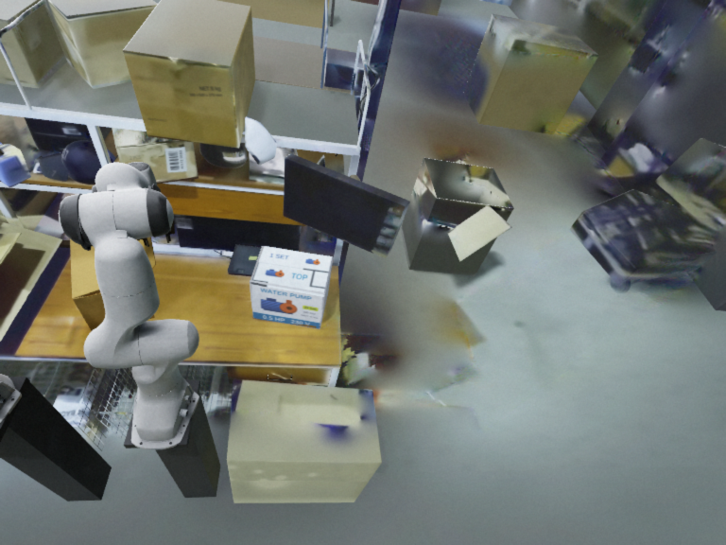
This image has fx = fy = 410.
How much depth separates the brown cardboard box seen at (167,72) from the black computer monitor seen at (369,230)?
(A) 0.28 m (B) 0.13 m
(A)
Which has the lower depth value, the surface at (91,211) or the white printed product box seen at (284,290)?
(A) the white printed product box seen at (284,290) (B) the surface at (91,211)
(B)
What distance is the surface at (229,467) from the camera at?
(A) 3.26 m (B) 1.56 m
(B)
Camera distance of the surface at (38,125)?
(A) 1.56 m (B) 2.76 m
(A)
